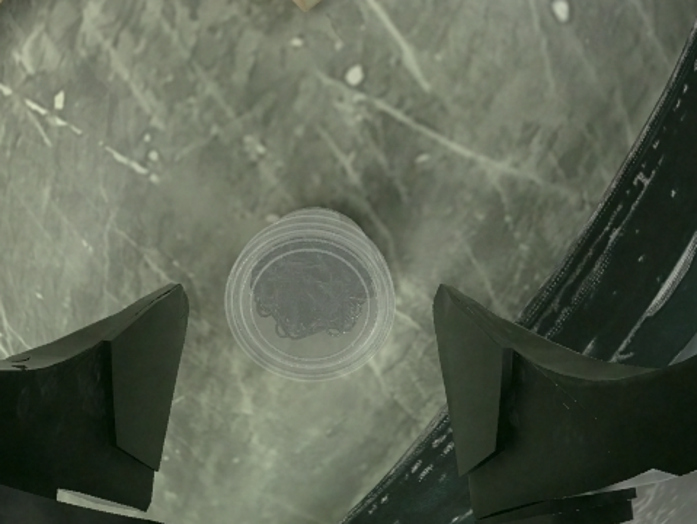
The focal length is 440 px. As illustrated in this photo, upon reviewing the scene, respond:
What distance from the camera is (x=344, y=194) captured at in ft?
0.640

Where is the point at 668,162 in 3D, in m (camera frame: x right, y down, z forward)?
(0.172, -0.055, 0.192)

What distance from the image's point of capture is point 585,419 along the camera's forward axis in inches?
2.44

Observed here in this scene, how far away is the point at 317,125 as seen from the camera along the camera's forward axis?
186 mm

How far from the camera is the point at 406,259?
8.05 inches

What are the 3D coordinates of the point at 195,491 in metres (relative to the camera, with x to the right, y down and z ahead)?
(-0.095, 0.144, 0.243)

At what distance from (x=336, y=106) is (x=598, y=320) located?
6.89 inches

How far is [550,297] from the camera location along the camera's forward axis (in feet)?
0.689

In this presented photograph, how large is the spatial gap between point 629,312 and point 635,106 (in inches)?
4.37

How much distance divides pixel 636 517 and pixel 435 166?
1.110 feet

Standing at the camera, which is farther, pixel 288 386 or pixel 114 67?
pixel 288 386

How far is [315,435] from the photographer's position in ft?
0.758

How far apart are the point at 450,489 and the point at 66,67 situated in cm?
31.7

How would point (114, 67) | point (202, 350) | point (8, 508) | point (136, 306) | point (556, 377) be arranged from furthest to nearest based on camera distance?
point (202, 350) → point (114, 67) → point (136, 306) → point (556, 377) → point (8, 508)

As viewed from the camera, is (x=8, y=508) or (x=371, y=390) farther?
(x=371, y=390)

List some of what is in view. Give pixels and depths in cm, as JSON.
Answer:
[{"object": "clear round container", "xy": [304, 213], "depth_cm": 17.8}]

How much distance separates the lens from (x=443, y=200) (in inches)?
7.77

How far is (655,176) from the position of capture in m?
0.194
